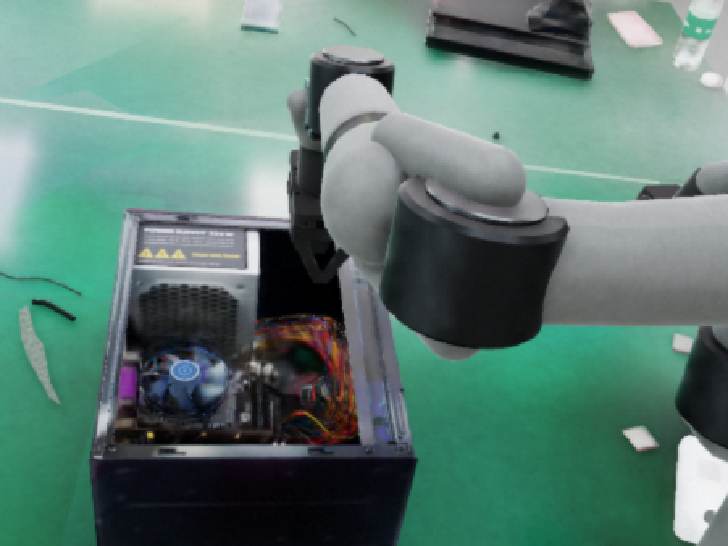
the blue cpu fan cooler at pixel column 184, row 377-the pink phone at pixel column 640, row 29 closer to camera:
the blue cpu fan cooler
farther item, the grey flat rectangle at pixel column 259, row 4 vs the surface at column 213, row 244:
the grey flat rectangle at pixel column 259, row 4
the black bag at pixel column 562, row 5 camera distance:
199.8 cm
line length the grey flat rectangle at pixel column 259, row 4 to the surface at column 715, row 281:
154.8 cm
